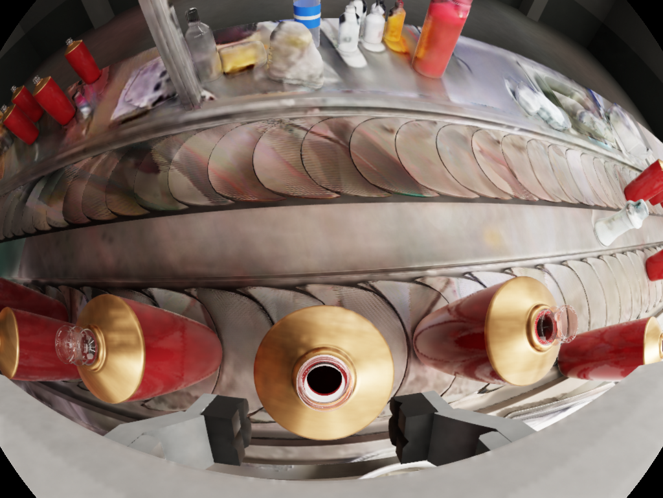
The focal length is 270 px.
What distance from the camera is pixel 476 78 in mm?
541

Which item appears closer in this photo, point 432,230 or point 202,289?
point 202,289

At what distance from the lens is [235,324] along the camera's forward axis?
0.301 meters

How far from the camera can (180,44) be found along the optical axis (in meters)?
0.329

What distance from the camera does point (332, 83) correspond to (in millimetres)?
491

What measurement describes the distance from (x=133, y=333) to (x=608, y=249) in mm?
781

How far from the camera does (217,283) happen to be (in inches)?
12.95

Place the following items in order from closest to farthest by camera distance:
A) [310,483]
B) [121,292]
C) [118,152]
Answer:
[310,483] → [121,292] → [118,152]

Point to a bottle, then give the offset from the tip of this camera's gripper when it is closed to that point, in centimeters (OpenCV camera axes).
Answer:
(296,366), offset (-1.3, 0.1, 4.2)

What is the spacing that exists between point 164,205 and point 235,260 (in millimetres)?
168

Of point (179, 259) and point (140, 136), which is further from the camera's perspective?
point (140, 136)

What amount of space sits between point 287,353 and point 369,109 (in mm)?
437

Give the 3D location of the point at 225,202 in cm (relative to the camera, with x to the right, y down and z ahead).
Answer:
(-15.3, -6.7, 35.9)

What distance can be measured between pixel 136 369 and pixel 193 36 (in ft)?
1.898

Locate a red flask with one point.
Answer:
(443, 27)

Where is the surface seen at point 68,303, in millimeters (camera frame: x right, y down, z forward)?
(-449, 92, 289)

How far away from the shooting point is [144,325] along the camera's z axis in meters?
0.143

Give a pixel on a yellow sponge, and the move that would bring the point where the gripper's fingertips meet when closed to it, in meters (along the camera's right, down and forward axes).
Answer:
(234, 65), offset (-0.211, -0.458, 0.386)

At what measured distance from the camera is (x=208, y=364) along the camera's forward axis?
23.3 centimetres

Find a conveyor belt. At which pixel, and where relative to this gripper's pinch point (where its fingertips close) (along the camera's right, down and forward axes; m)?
(548, 179), offset (0.450, -0.199, 0.331)

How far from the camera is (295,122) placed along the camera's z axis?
416 millimetres
